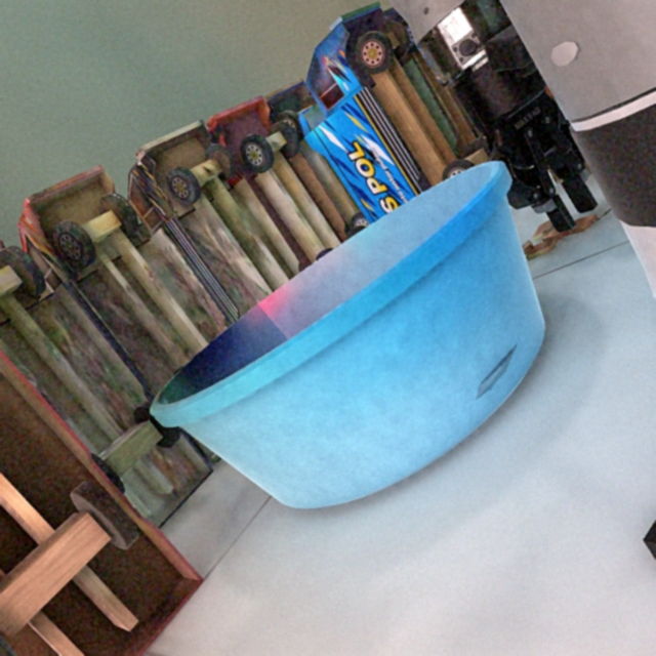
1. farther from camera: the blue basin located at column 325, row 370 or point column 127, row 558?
Point column 127, row 558
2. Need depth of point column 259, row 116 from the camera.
Roughly 85.0 cm
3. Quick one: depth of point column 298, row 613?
Roughly 31.1 cm
